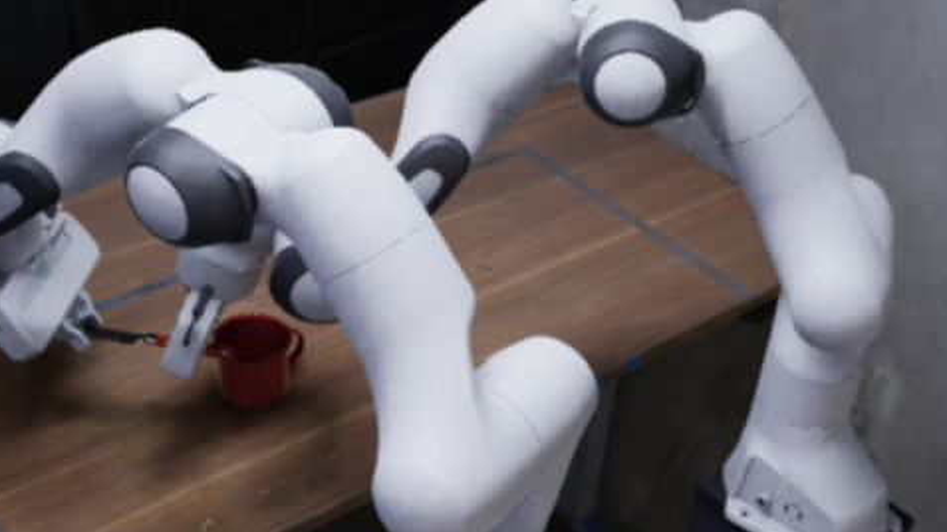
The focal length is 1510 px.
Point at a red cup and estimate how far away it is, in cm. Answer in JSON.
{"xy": [255, 380], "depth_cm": 179.7}
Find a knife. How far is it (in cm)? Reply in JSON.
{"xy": [112, 332], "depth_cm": 170.4}
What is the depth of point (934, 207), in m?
2.147
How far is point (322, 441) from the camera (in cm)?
179.6
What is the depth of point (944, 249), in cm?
216.0
